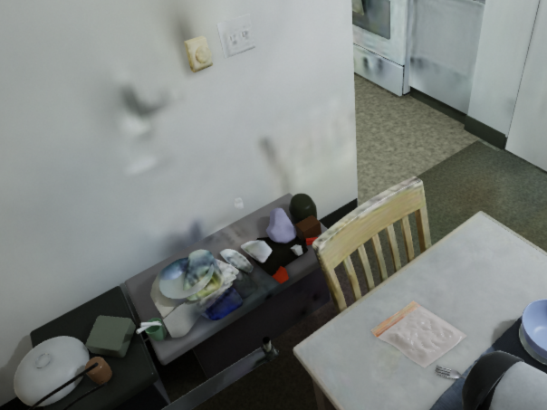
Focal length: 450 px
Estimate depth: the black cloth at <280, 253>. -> 5.9 feet
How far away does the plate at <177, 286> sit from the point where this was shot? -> 5.3 feet
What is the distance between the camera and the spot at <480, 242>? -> 4.3 feet
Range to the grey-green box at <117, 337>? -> 5.2 feet
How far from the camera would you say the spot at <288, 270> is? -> 5.7 feet
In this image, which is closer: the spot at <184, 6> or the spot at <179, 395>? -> the spot at <184, 6>
